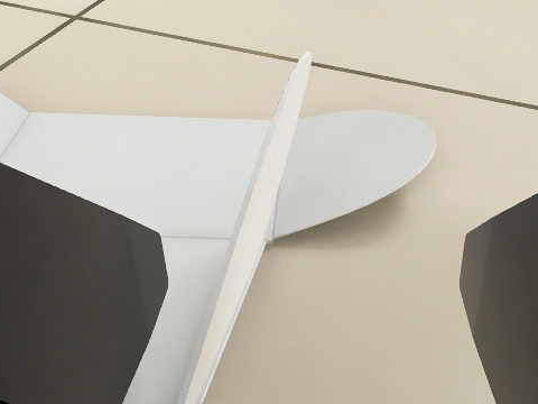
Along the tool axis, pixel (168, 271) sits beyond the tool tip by 2.6 inches.
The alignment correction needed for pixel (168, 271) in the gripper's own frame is 1.9 inches left and 2.1 inches down.
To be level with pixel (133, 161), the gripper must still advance 5.8 inches.
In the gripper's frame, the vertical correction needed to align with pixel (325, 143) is 2.1 inches down.
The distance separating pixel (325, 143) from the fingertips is 6.4 inches.
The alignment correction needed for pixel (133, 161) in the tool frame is 3.2 inches left and 2.3 inches down.
